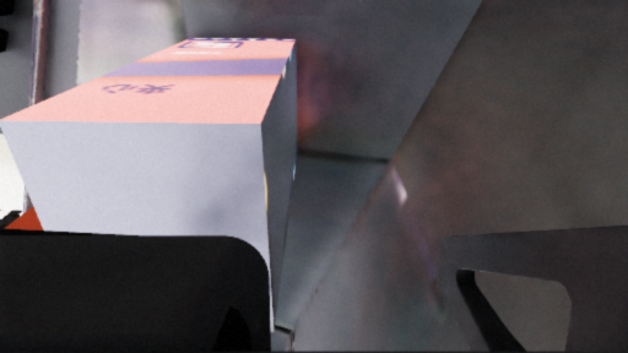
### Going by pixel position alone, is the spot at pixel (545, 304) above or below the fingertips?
below

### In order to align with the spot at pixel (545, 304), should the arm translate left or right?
right

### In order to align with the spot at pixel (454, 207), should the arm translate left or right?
right

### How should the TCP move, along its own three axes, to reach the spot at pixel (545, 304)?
right by 9.3 cm; down by 2.3 cm; forward by 0.7 cm

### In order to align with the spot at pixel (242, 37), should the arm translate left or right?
left

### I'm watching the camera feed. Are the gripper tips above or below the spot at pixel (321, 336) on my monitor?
above

